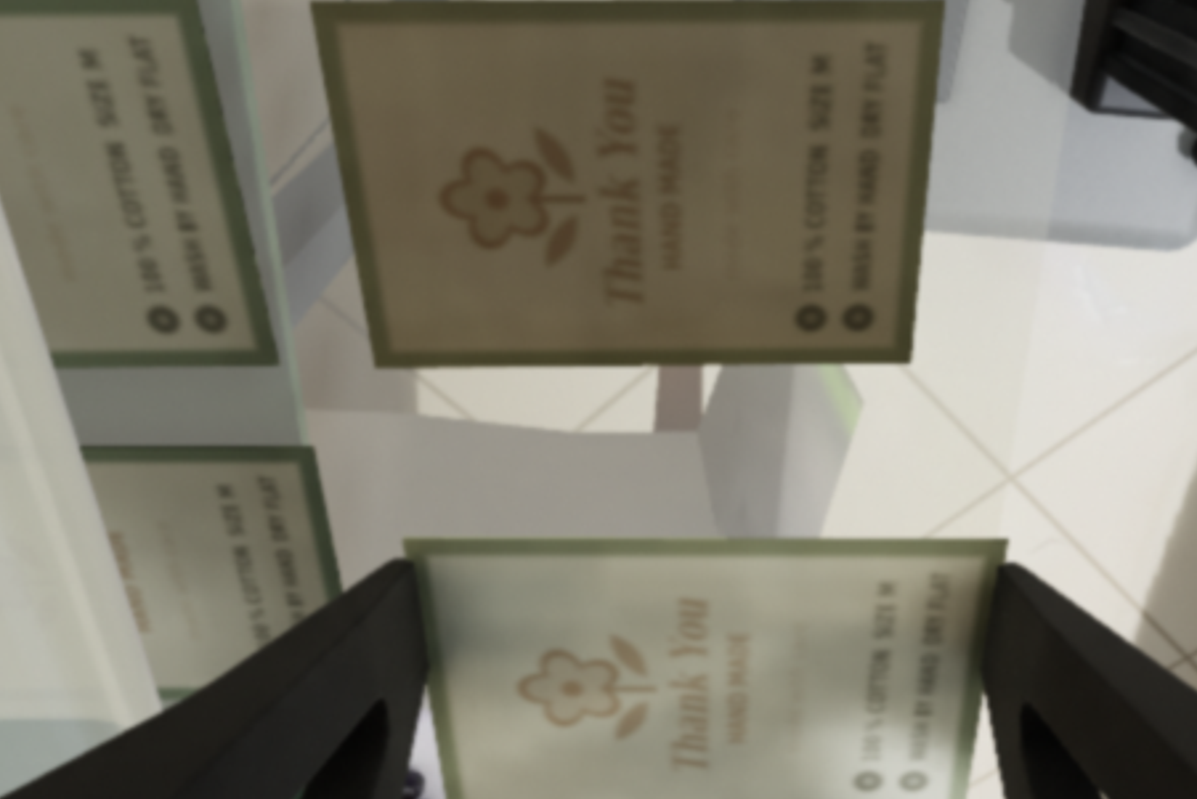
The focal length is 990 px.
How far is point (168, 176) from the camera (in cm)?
10.9
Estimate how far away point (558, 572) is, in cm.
10.7
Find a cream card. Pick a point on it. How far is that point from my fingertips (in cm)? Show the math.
Where the fingertips would meet: pixel (706, 606), depth ≈ 11.2 cm
Cream card: pixel (577, 203), depth ≈ 10.8 cm
Forward = object depth - fingertip depth = 10.8 - 11.2 = -0.4 cm
Right of the fingertips ≈ -1.4 cm
Down from the fingertips ≈ -4.5 cm
Distance = √(forward² + right² + down²) = √((-0.4)² + (-1.4)² + (-4.5)²) = 4.7 cm
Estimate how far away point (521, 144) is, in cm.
10.5
